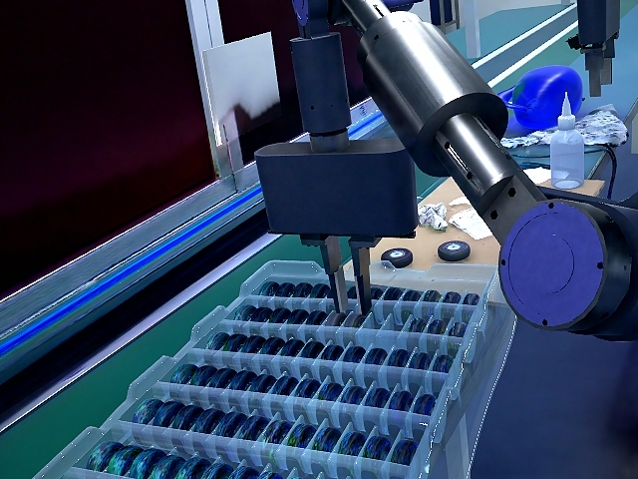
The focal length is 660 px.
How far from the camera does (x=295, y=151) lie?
646mm

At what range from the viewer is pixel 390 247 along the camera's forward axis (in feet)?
3.16

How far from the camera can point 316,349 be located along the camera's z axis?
0.67 meters

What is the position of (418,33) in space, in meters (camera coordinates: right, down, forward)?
(0.071, -0.148, 0.476)

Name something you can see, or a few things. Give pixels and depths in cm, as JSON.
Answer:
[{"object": "clear white squeeze bottle", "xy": [571, 173], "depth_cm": 104.7}]

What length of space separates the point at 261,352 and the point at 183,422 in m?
0.12

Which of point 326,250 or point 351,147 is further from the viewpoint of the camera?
point 326,250

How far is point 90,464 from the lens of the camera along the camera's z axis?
22.05 inches

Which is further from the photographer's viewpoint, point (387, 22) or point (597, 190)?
point (597, 190)

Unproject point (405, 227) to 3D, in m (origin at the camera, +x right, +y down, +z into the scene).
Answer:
(0.081, -0.012, 0.623)

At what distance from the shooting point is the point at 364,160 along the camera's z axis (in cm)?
60.4

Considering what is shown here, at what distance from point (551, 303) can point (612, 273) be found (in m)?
0.04

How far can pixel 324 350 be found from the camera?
659 mm

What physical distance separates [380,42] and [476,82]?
8.6cm

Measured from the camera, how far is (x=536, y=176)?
1.14 meters

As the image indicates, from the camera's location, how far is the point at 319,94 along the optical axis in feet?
1.96

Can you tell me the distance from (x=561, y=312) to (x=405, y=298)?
37.6 cm

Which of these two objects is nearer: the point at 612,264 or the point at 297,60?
the point at 612,264
